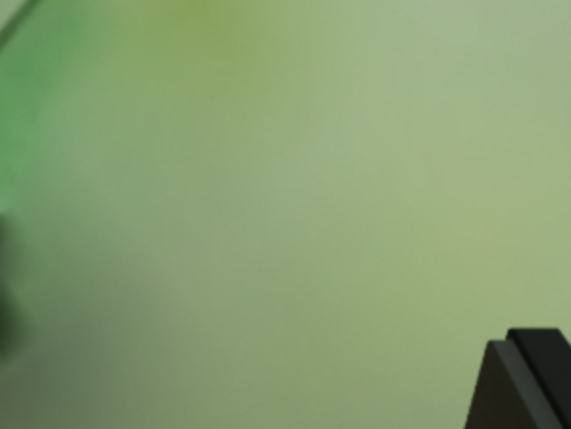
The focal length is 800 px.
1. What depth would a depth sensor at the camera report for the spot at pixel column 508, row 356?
around 107 mm
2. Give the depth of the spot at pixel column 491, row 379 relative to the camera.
around 109 mm
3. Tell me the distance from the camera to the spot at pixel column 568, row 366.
around 105 mm
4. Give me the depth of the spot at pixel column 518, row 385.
around 103 mm
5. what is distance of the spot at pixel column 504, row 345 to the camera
around 109 mm
